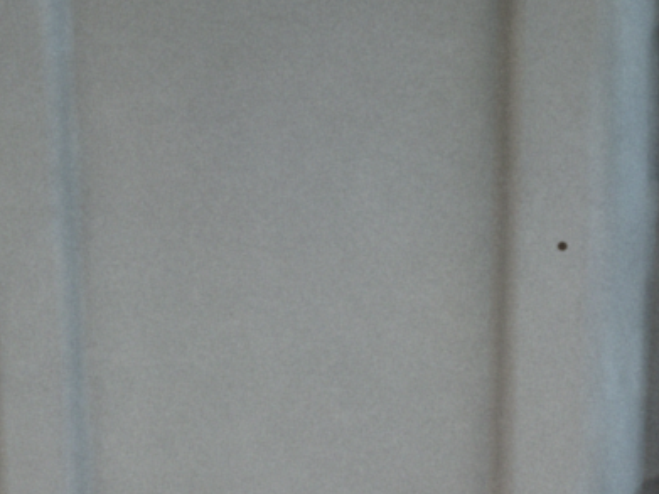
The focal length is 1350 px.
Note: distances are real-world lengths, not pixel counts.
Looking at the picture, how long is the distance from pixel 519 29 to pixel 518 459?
7.1 cm

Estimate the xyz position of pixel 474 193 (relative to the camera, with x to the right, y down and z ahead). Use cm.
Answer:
(2.4, -0.9, 21.9)

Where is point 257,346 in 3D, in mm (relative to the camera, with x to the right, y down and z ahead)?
(-12, 17, 232)

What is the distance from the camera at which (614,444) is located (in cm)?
22.9

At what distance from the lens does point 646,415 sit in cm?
24.4

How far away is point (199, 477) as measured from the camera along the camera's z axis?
240 millimetres

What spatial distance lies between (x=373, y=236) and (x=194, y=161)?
0.032m

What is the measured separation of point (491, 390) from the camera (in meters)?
0.227

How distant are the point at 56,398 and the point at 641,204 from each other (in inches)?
4.18

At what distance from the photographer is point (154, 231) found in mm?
230

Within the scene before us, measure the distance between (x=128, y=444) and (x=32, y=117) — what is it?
2.37 inches

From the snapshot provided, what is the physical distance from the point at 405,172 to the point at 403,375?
3.5 cm

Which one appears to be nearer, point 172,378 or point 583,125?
point 583,125

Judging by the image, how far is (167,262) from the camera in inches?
9.10

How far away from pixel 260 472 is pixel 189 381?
0.020 metres

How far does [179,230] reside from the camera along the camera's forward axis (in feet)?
0.752

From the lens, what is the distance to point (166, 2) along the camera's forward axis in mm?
220

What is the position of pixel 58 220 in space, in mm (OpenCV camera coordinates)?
(-46, -5, 230)

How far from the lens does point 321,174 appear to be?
223 mm
